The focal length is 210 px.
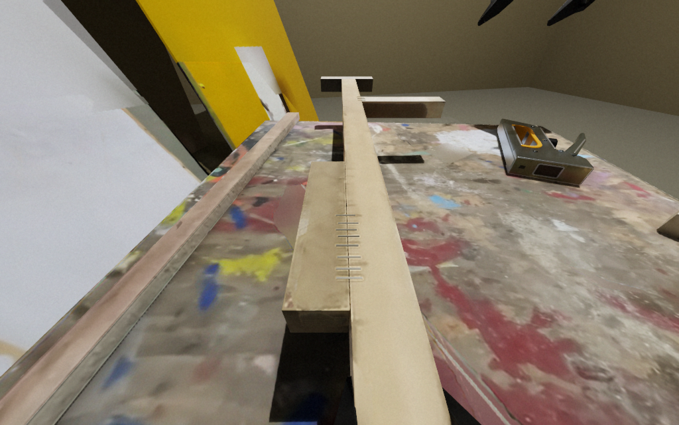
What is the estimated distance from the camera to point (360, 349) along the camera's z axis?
0.213 ft

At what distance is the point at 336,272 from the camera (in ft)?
0.279

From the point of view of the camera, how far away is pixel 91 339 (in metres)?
0.127

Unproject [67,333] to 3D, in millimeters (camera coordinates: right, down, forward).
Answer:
(-164, 73, 129)

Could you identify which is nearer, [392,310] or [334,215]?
[392,310]

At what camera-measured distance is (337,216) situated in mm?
109

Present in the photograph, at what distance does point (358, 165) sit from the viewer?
0.487 ft

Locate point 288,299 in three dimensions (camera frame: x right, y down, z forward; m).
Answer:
(-0.018, 0.031, 0.077)

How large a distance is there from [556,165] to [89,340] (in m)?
0.446

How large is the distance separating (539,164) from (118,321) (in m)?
0.423

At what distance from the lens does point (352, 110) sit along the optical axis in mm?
241

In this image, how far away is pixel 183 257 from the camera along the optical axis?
183 mm

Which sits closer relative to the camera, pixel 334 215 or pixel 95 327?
pixel 334 215

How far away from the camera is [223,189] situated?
243 millimetres

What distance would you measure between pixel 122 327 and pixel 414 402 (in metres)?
0.181

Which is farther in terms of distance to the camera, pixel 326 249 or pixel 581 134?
pixel 581 134
